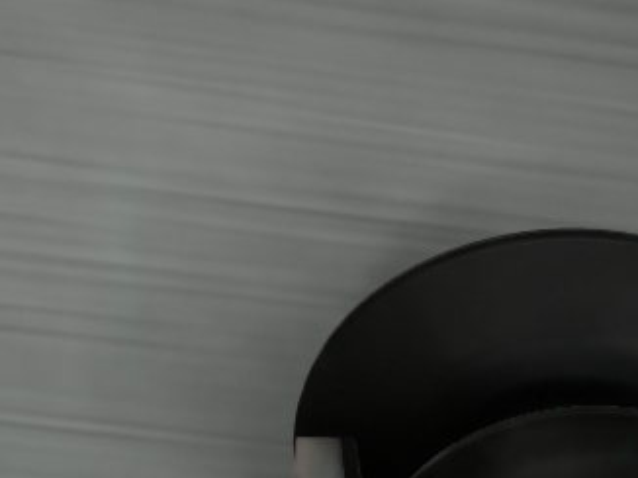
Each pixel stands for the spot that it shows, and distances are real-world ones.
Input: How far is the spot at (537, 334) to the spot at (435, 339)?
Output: Around 11 mm.
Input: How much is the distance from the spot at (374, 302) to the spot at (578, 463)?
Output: Around 29 mm.
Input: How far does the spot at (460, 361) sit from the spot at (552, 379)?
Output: Around 10 mm.
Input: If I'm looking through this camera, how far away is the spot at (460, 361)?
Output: Around 159 mm.
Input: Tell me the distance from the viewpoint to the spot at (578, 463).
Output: Around 142 mm.
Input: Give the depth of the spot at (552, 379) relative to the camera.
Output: Around 157 mm.
